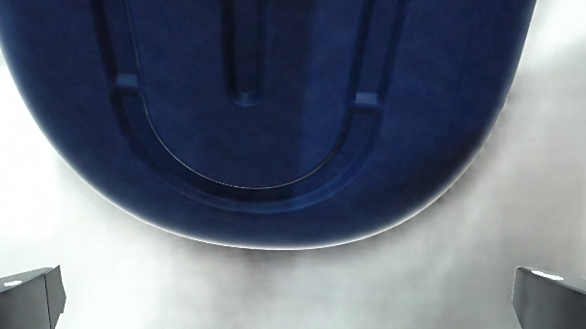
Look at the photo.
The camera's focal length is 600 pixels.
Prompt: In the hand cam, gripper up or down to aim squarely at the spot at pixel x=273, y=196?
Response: up

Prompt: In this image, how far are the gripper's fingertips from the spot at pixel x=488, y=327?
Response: 0.070 m

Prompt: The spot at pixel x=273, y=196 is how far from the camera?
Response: 0.120 m

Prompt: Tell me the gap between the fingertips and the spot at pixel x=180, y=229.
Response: 0.029 m

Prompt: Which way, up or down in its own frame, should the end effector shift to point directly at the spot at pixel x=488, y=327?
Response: down

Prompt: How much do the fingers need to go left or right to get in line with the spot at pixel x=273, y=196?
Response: left: 0.003 m

